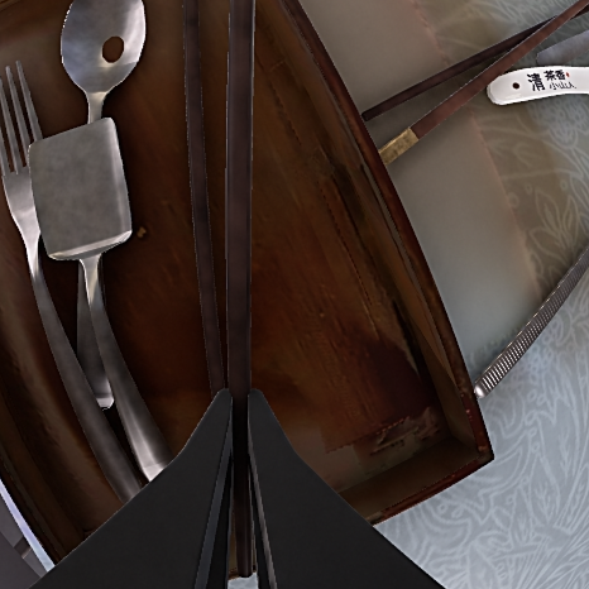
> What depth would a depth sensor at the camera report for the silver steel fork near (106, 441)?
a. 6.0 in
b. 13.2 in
a
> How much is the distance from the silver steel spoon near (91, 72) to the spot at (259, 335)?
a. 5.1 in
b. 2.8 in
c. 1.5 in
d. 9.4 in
a
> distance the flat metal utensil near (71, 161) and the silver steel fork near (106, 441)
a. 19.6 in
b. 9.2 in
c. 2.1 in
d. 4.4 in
d
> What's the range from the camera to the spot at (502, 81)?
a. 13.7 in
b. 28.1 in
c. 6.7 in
c
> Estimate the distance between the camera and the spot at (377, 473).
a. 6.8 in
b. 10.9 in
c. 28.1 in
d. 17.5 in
a
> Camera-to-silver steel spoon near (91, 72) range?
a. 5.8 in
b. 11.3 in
a
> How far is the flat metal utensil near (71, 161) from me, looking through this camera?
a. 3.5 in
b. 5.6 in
b
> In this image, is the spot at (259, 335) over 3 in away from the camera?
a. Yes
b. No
a
